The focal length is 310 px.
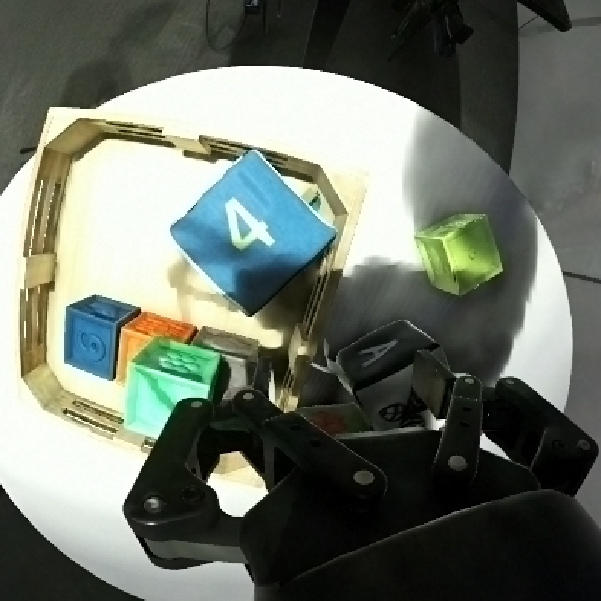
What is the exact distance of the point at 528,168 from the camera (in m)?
0.893

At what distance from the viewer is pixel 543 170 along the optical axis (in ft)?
2.664

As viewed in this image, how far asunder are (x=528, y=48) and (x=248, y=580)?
2.021 meters

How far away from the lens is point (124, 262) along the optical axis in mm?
255

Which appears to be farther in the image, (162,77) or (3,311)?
(162,77)

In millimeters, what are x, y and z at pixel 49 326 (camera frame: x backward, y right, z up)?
(-260, -269, -29)

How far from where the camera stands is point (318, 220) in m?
0.191

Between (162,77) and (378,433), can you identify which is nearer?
(378,433)

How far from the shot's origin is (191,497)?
0.195ft

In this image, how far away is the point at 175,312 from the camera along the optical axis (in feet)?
0.888

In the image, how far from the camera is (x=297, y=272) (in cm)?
19.7

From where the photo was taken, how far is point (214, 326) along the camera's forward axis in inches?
10.90

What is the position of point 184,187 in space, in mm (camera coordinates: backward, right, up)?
(-247, -100, 99)

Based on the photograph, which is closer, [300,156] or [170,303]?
[300,156]

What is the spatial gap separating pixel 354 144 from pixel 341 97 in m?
0.049

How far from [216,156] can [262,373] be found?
0.655ft

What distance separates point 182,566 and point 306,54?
88.2cm
